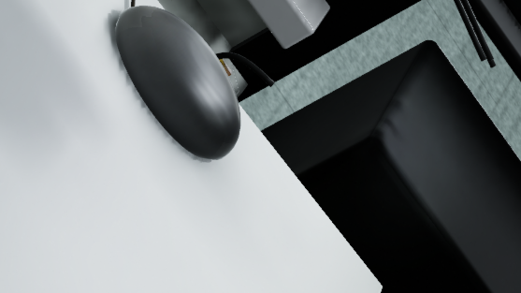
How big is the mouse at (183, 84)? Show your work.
True span ≈ 10.9 cm
Edges: (132, 6), (229, 152)
Span in the image = √((229 − 132)² + (152 − 6)²) = 175 px
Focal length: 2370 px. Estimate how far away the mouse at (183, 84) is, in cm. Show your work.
Depth = focal length × true span ÷ span in the image = 2370 × 10.9 ÷ 175 = 147.6 cm
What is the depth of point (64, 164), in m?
1.36
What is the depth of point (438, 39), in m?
3.49
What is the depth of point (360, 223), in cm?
174.8
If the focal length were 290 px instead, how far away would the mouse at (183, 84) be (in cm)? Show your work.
Depth = focal length × true span ÷ span in the image = 290 × 10.9 ÷ 175 = 18.1 cm
